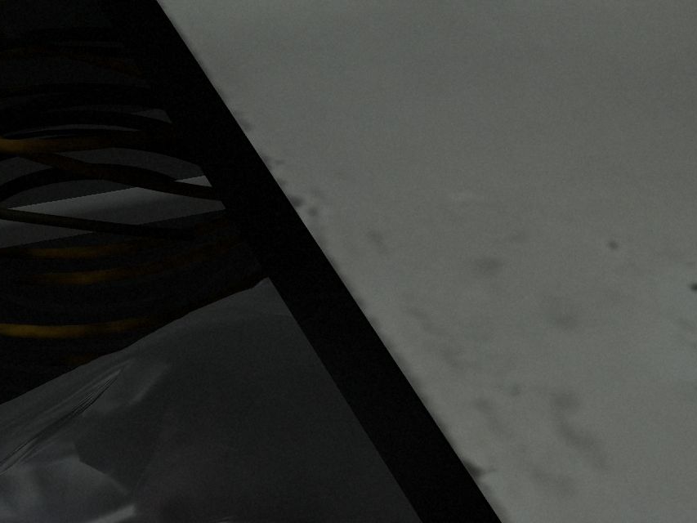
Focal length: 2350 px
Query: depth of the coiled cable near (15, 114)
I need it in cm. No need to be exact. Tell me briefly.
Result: Looks like 110 cm.
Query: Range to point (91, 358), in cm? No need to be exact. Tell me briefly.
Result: 98 cm from the camera.
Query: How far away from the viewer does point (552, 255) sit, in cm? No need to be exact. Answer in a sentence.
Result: I'd say 53 cm.
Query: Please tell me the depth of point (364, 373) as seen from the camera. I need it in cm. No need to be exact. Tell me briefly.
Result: 52 cm or so.
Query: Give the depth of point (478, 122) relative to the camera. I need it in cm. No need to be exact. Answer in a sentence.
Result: The depth is 57 cm.
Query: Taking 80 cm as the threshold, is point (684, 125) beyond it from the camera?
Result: no
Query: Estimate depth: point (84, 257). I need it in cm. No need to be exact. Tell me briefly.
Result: Approximately 92 cm.
